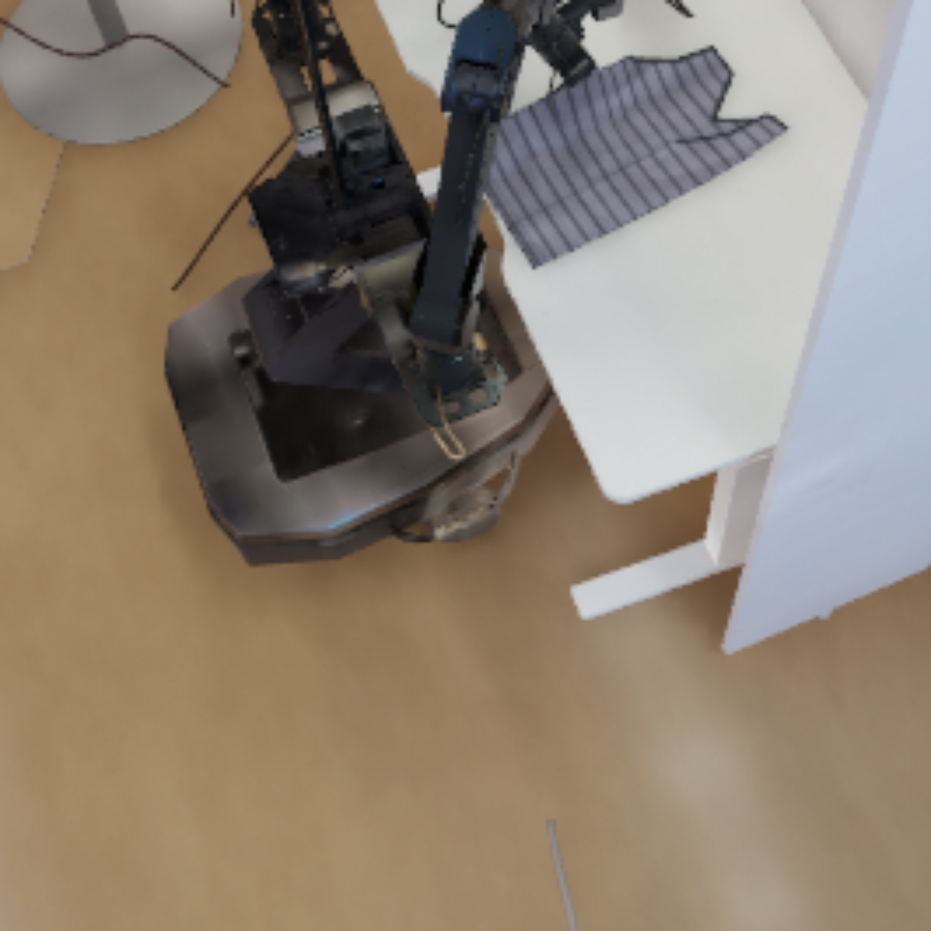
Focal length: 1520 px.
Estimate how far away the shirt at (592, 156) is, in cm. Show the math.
Physical size: about 40.4 cm
Edge pixels: (497, 208), (730, 82)
Size in pixels = sqrt((730 - 497)^2 + (208 - 82)^2) = 265 px
Distance from the camera = focal length * physical size / size in pixels = 1520 * 40.4 / 265 = 231.7 cm
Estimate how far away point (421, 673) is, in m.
2.701
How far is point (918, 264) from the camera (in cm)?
153.9
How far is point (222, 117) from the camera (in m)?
3.325
